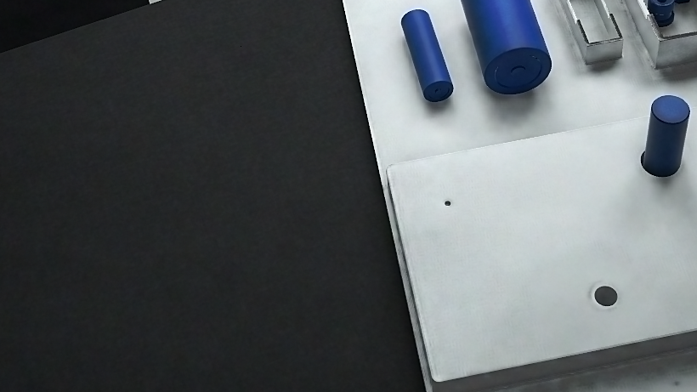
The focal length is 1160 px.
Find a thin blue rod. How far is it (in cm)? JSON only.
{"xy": [430, 53], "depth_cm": 56.3}
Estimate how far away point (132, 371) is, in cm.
48.2
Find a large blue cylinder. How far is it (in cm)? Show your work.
Position in the image: (513, 46)
Edges: (472, 40), (536, 18)
Size in the image = √((536 − 472)² + (40 − 18)²) = 68 px
Actual size ≈ 3.2 cm
Depth = focal length × actual size / size in the image = 1160 × 3.2 / 68 = 54.6 cm
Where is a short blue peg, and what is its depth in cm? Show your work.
Position in the image: (665, 151)
Edges: (647, 133), (685, 138)
Size in the image = √((685 − 647)² + (138 − 133)²) = 38 px
Actual size ≈ 1.5 cm
Depth = focal length × actual size / size in the image = 1160 × 1.5 / 38 = 45.8 cm
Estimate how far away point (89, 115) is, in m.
0.581
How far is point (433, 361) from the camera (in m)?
0.453
